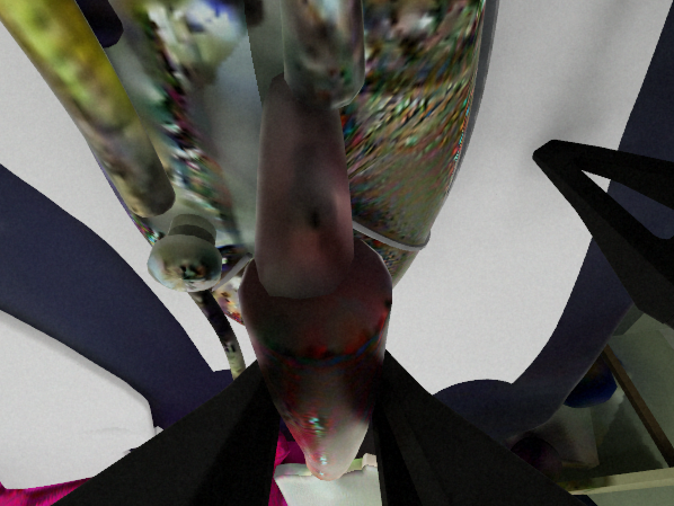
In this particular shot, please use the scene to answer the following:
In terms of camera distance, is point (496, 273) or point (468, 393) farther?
point (468, 393)

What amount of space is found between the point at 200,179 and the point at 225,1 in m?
0.042

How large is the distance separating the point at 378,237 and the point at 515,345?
0.844 ft

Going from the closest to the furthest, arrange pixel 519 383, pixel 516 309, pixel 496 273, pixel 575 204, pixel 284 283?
pixel 284 283
pixel 575 204
pixel 496 273
pixel 516 309
pixel 519 383

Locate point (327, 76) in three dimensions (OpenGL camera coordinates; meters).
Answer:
(-0.002, 0.031, -0.064)

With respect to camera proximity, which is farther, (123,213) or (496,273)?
(496,273)

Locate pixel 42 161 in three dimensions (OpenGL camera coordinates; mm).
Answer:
(-121, 37, -149)

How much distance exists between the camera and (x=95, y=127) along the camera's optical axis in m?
0.067

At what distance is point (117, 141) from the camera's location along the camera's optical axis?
7.0 centimetres

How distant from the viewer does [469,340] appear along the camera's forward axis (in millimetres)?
306

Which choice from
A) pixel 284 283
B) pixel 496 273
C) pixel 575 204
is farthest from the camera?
pixel 496 273

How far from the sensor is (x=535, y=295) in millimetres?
262

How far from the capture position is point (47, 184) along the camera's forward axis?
15.7cm

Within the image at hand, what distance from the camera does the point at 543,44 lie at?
0.442ft

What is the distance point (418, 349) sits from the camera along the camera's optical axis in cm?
31.1

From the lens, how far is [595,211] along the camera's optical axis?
0.447ft

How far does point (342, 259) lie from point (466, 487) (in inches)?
1.40

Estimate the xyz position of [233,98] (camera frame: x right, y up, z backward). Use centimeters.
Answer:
(-2.5, 3.7, -8.8)

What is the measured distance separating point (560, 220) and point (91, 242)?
0.828ft

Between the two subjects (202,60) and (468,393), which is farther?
(468,393)

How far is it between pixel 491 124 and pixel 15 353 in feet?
1.058

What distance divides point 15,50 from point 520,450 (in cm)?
198.0

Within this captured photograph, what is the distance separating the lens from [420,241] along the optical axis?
0.467ft
